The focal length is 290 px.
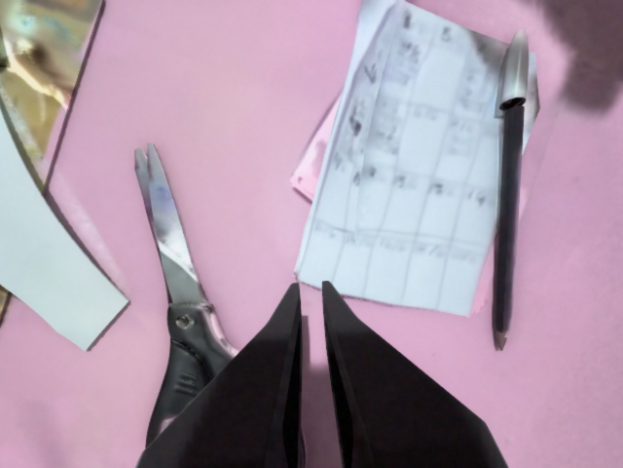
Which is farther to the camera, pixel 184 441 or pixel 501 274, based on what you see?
pixel 501 274

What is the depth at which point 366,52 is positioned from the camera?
15.7 cm

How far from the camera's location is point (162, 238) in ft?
0.519

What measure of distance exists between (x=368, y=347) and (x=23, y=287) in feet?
0.619

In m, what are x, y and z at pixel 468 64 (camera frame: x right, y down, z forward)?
(0.090, -0.096, 0.160)

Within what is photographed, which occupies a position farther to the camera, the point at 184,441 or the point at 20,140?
the point at 20,140

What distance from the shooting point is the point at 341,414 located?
0.089 meters

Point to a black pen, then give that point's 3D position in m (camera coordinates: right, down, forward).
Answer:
[504,321], at (0.112, 0.051, 0.162)

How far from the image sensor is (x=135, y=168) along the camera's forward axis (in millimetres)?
157

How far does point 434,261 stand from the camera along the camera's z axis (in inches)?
6.49

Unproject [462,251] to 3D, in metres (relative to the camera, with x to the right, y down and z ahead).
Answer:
(0.090, 0.010, 0.166)

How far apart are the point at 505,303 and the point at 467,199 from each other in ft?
0.209

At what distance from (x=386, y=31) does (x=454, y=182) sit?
91mm

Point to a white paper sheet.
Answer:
(54, 280)

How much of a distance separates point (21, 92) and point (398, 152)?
0.660 feet

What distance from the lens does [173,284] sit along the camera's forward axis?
16.0 centimetres

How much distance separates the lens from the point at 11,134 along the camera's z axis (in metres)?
0.154

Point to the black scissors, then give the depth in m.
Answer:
[196, 320], 0.158 m

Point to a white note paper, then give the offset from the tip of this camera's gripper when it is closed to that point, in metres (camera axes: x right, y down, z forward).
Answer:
(422, 89), offset (0.063, -0.106, 0.042)

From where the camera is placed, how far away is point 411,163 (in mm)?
162

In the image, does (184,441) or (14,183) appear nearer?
(184,441)
